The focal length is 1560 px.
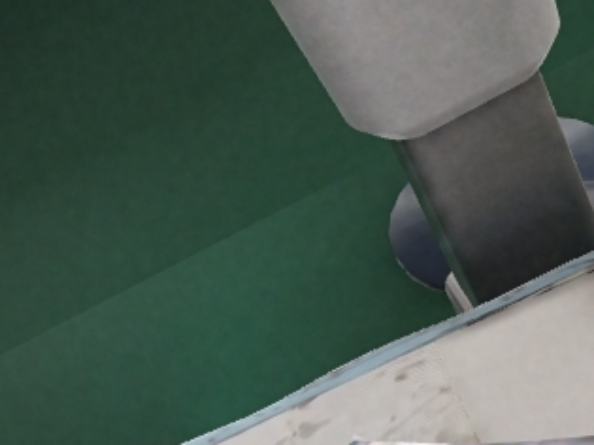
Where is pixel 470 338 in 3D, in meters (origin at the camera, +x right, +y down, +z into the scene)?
(0.111, 0.075, 1.015)

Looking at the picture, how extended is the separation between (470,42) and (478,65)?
1.8 cm

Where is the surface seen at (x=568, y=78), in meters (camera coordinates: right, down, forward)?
(0.403, -0.215, 2.396)

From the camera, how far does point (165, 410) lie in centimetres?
220.2

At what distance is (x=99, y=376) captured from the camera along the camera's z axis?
7.603 ft

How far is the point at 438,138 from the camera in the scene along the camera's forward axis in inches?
40.49

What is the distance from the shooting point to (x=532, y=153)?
3.463ft

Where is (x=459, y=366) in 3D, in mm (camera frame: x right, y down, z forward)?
(102, 91, 1000)

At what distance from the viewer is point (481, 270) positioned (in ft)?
3.599

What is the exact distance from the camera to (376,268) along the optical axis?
7.375 ft

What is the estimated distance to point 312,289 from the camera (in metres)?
2.270

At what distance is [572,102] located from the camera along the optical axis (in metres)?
2.349

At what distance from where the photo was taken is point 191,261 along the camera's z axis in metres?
2.437
